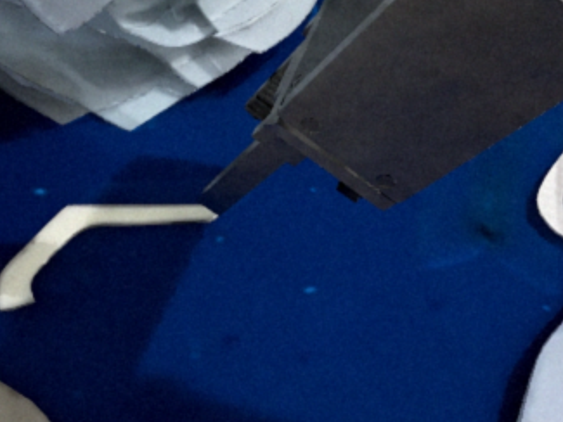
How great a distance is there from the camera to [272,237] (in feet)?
1.154

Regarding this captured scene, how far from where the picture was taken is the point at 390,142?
170 millimetres

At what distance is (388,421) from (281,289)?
0.081 m

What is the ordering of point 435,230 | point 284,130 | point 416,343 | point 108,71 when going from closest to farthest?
point 284,130
point 416,343
point 435,230
point 108,71

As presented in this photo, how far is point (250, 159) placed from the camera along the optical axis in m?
0.259

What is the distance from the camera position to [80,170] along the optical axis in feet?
1.241

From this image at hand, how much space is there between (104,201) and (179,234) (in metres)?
0.046

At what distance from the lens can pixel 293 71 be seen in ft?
0.617

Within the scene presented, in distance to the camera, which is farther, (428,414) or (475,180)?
(475,180)

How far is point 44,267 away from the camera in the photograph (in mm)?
338

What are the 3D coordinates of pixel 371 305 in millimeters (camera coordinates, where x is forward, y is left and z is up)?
(327, -44, -46)

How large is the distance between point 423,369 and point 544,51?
0.654ft

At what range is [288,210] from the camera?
14.32 inches

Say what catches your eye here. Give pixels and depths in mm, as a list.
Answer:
- cream angled scrap (21, 267): 333 mm

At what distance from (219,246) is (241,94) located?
11.7 centimetres

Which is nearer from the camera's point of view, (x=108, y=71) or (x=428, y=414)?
(x=428, y=414)

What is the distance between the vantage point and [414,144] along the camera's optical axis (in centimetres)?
16.7

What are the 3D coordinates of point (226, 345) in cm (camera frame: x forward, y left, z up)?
(31.3, 2.5, -6.1)
